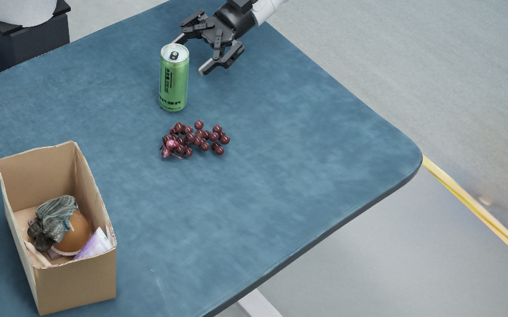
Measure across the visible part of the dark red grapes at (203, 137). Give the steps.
Actual size: about 12.8 cm
Endpoints: (163, 142), (228, 135)
Size in the image = sqrt((228 - 163)^2 + (142 - 135)^2) = 65 px
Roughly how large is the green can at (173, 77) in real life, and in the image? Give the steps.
Actual size: about 14.7 cm
Endpoints: (173, 112), (174, 43)
Size in the image = sqrt((174 - 173)^2 + (112 - 43)^2) = 69 px
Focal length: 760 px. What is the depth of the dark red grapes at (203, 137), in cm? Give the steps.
Distance from the camera = focal length * actual size / size in the image = 760 * 12.8 / 65 = 149.7 cm
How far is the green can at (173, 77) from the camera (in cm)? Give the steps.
Distance from the camera = focal length * actual size / size in the image = 760 * 14.7 / 69 = 161.9 cm
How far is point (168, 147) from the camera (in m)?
1.477
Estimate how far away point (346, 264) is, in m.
2.284
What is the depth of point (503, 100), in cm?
283.1
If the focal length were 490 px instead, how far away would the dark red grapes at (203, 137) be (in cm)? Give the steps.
Distance from the camera = focal length * actual size / size in the image = 490 * 12.8 / 65 = 96.5 cm
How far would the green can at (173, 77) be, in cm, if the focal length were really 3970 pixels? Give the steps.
Distance from the camera = focal length * actual size / size in the image = 3970 * 14.7 / 69 = 845.8 cm
